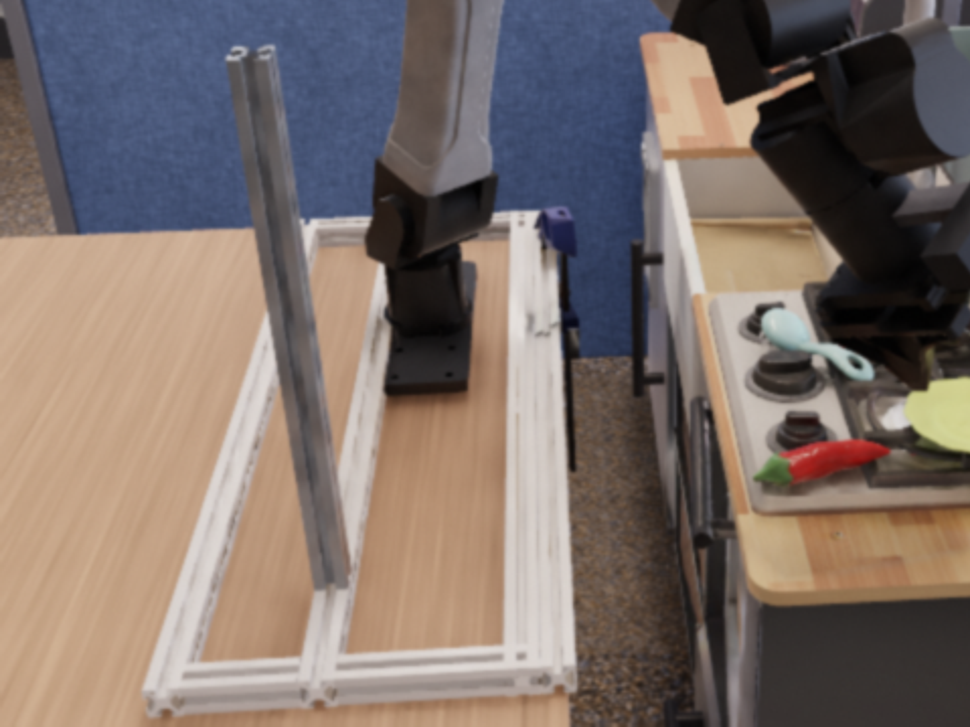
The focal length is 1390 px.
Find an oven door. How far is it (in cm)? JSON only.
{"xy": [703, 679], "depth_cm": 127.4}
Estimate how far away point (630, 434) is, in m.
1.945
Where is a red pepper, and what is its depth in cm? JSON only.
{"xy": [817, 462], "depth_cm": 90.7}
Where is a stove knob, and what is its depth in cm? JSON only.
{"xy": [798, 377], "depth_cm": 100.8}
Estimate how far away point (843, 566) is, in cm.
86.2
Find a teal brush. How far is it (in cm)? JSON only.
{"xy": [776, 327], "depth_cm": 103.5}
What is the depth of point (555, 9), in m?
1.794
